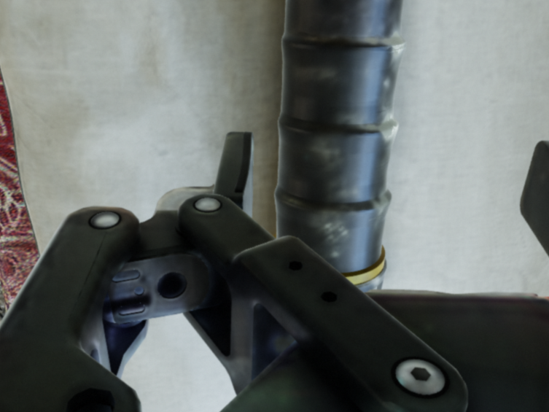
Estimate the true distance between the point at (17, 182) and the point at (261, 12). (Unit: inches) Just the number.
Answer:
8.0
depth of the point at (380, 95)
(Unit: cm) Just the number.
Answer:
21.3
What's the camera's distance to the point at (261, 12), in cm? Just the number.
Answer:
23.6
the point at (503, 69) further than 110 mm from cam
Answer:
yes
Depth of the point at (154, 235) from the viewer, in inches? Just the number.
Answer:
4.7
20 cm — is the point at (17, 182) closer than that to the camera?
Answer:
no
